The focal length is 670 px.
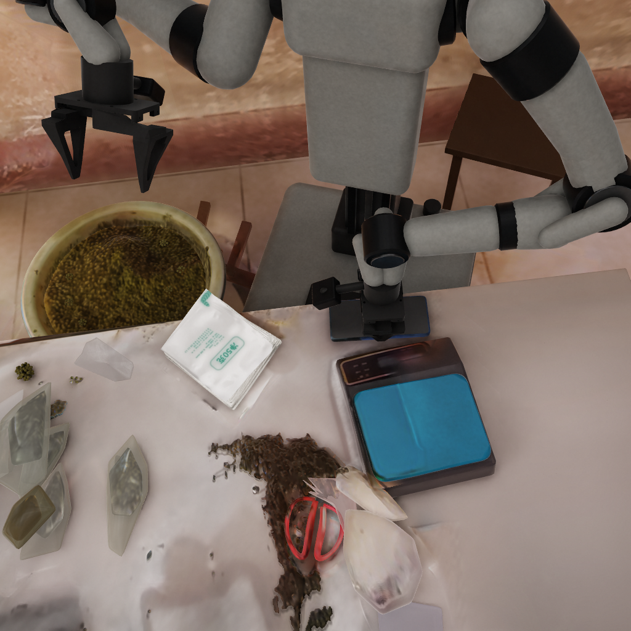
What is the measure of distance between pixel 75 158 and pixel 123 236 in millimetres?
563

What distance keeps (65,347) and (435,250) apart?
65.8 centimetres

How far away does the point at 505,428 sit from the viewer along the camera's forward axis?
3.469 ft

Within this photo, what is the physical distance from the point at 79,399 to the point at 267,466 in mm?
337

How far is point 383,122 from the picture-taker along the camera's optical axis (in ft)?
3.174

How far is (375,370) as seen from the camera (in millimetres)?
1069

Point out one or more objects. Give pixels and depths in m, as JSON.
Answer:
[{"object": "white bag", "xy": [220, 344], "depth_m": 1.097}, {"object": "pale green bag", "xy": [127, 489], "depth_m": 1.003}]

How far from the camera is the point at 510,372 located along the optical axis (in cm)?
110.2

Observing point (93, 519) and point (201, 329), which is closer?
point (93, 519)

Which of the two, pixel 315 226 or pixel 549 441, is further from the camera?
pixel 315 226

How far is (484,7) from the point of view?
687mm

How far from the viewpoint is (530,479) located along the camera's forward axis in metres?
1.019

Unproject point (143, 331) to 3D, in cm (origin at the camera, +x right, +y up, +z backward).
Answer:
(-29.6, -2.8, -116.3)

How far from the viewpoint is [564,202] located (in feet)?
2.838

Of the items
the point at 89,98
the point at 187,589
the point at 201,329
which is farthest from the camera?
the point at 201,329

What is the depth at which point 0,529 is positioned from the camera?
3.326 ft

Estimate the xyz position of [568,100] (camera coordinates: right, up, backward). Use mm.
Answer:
(275, 234, -732)

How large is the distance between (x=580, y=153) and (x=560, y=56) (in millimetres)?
128
